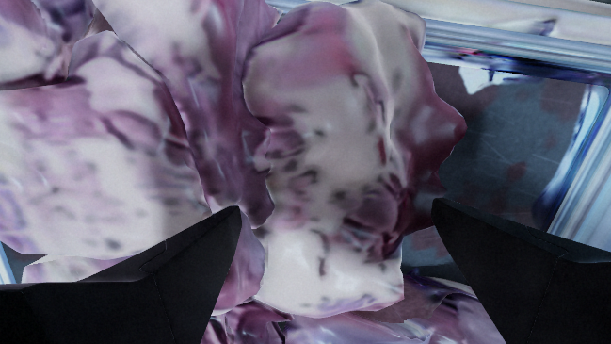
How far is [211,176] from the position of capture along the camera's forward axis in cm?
12.3

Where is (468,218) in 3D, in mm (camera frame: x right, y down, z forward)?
(57, 16, 83)

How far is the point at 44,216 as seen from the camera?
0.130m

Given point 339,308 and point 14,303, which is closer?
point 14,303

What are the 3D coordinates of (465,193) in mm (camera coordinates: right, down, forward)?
(155, 21, 227)

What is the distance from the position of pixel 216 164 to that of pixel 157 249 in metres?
0.055

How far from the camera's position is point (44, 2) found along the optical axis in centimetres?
12.0

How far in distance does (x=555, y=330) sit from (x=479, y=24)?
0.155 meters

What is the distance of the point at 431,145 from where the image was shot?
12.6cm

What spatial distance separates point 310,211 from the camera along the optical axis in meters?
0.144

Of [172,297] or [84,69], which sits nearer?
[172,297]

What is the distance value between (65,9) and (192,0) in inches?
3.15

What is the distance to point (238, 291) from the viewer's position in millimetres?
138

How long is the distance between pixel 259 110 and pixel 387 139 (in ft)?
0.225

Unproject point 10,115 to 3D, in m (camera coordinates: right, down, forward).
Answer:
(-0.133, -0.026, 0.116)

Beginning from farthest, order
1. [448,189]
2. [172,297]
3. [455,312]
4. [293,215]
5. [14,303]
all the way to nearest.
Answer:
[448,189] > [455,312] > [293,215] > [172,297] > [14,303]

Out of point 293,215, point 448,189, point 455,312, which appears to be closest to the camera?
point 293,215

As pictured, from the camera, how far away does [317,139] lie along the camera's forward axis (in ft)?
0.380

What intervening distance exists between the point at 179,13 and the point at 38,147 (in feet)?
0.315

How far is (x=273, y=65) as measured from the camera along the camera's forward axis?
0.123m

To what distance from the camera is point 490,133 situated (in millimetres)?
205

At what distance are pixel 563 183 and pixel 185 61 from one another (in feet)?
1.063
